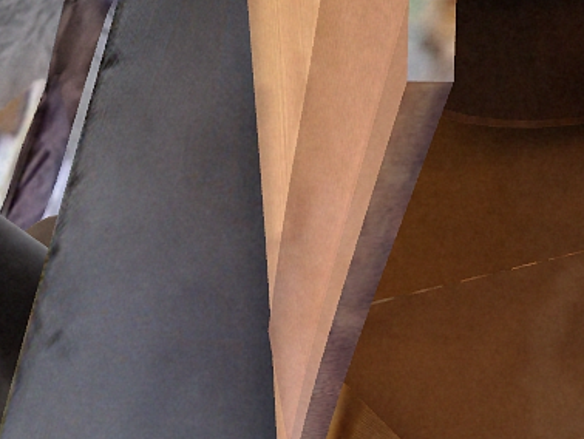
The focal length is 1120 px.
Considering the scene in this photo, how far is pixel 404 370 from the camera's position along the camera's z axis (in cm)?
27.2

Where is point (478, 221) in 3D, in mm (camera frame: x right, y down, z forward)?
(46, 1, 281)

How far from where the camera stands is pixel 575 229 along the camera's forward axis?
0.269 m

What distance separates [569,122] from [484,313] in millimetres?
51

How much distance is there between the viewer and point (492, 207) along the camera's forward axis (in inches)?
11.06

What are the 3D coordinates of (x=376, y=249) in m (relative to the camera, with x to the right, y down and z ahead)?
(0.011, 0.004, 0.152)

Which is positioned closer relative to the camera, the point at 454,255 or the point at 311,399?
the point at 311,399

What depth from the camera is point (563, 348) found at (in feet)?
0.846

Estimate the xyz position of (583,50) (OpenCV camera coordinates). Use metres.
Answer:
(0.073, -0.042, 0.283)

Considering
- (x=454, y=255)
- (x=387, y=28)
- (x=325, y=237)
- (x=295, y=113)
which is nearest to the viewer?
(x=387, y=28)

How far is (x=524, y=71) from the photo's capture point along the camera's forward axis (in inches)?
11.03

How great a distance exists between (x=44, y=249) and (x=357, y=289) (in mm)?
462

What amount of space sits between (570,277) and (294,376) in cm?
7.8

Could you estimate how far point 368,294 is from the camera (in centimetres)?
16.4

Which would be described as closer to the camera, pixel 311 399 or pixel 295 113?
pixel 311 399

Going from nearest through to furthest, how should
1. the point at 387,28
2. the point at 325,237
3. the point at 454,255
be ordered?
the point at 387,28 → the point at 325,237 → the point at 454,255

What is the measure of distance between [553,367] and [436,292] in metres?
0.035

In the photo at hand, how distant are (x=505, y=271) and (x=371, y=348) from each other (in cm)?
3.8

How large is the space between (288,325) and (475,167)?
0.078 m

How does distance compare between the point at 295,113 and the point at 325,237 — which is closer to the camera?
the point at 325,237

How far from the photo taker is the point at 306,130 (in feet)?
0.672

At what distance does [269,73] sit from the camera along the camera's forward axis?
0.915 ft

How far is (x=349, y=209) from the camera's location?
0.508 ft
